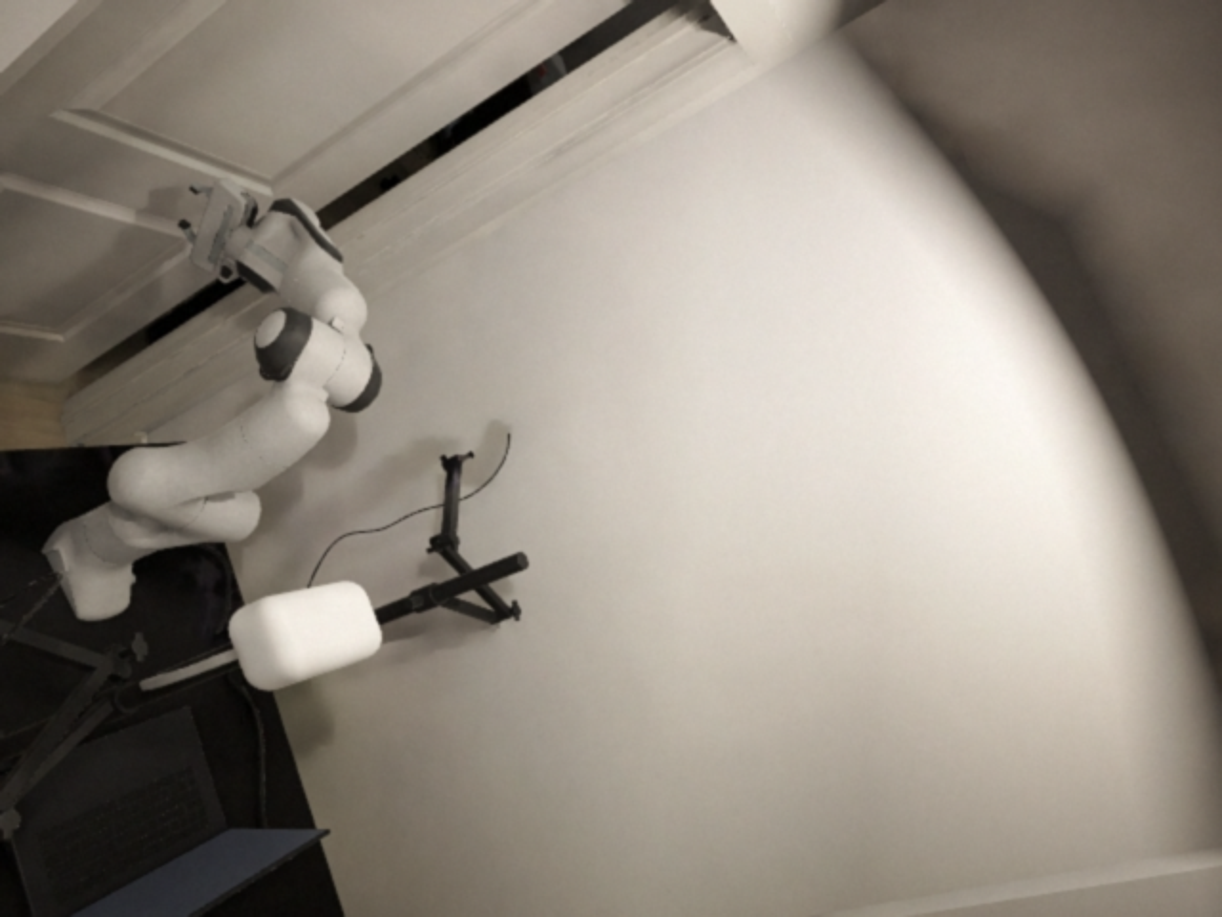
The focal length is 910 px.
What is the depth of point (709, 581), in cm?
166.3
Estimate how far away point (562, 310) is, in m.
1.914
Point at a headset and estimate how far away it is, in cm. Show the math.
Location: (273, 646)
Edge pixels: (141, 686), (372, 609)
Size in the image = √((372 − 141)² + (686 − 609)²) = 243 px
Actual size ≈ 28.5 cm
Distance from the camera = focal length × actual size ÷ size in the image = 910 × 28.5 ÷ 243 = 106.7 cm
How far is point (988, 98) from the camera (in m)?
1.550
